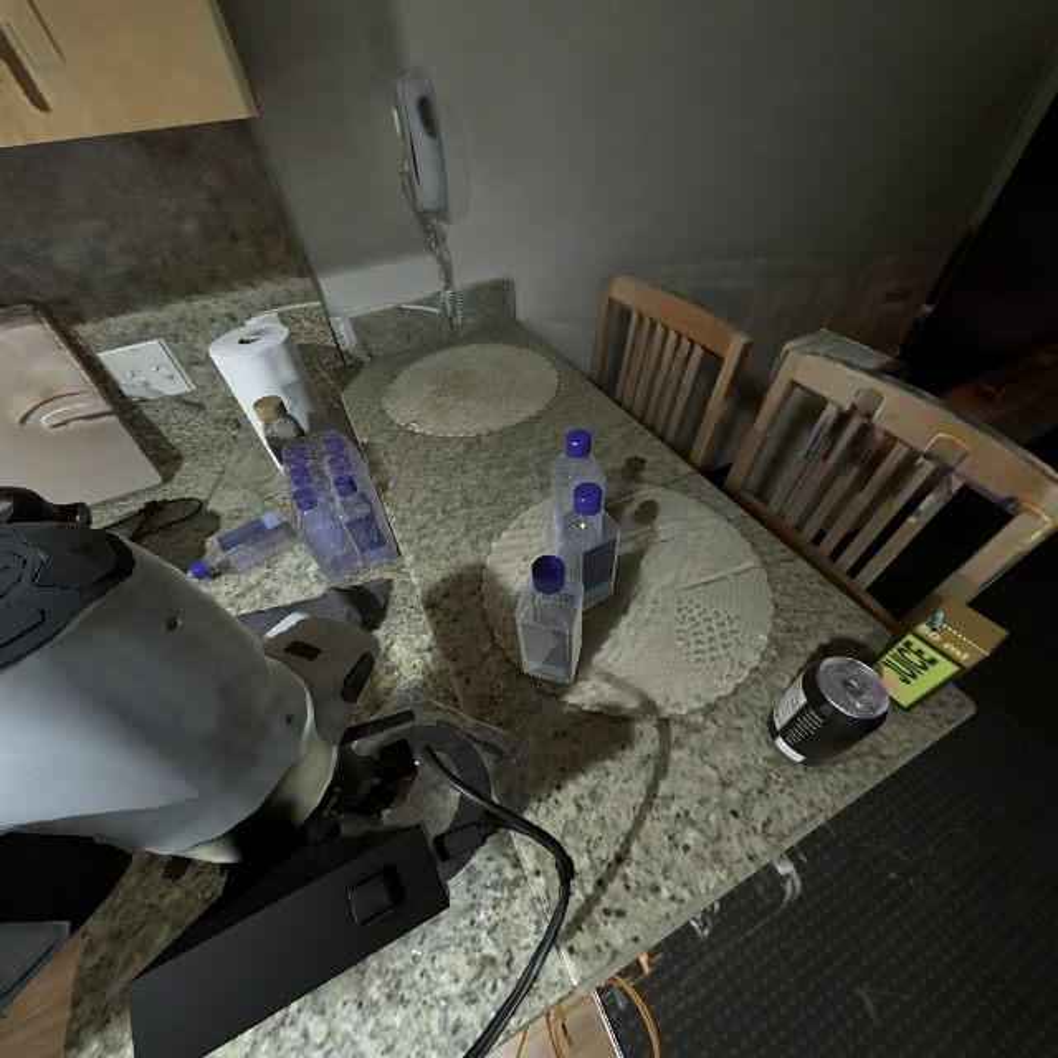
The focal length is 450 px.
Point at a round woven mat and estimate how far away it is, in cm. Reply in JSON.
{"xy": [462, 379], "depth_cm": 101.6}
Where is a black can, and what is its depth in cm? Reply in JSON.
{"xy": [843, 690], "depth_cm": 38.6}
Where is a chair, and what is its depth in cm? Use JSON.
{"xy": [1002, 458], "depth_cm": 61.3}
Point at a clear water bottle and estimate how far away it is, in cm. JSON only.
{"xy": [554, 617], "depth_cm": 42.6}
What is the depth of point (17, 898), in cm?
12.9
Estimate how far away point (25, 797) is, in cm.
12.7
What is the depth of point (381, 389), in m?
1.017
